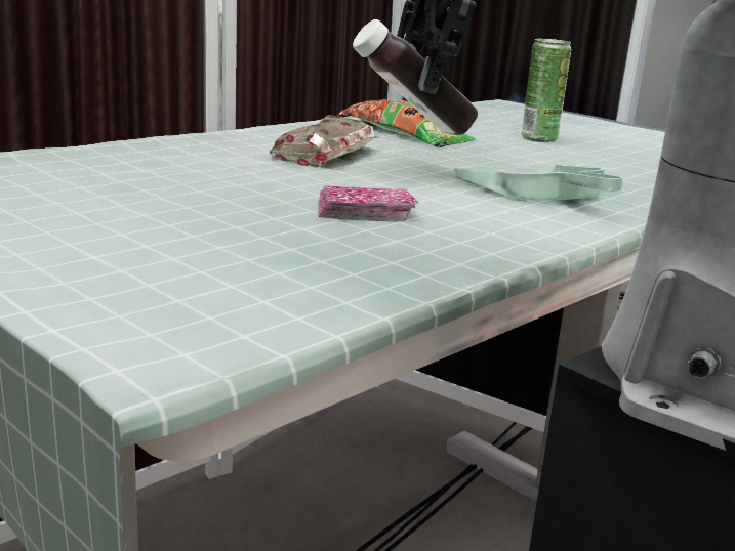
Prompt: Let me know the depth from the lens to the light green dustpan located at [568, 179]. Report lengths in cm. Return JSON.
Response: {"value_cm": 93.5}

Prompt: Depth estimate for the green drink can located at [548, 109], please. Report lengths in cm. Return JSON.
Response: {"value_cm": 126.2}

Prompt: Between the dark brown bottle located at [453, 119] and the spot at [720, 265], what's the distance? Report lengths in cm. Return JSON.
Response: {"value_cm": 53.8}

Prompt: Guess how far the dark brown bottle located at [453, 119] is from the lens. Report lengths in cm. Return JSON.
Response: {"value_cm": 98.0}

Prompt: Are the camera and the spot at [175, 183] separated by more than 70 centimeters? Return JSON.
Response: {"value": true}

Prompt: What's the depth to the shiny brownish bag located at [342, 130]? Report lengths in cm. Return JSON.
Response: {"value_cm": 109.8}

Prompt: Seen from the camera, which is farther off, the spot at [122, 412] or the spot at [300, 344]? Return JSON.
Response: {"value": "spot at [300, 344]"}

